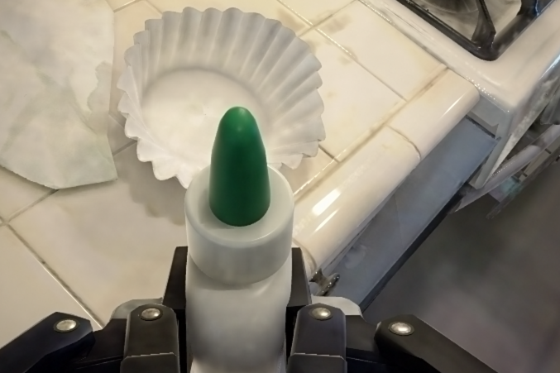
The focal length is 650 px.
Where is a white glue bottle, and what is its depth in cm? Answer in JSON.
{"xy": [222, 330], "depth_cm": 15.4}
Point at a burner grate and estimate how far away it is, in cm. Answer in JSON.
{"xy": [485, 40], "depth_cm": 65.3}
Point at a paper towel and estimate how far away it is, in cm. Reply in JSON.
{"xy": [36, 40], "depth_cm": 48.5}
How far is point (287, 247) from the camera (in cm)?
15.7
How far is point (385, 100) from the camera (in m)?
0.57
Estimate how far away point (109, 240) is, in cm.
41.2
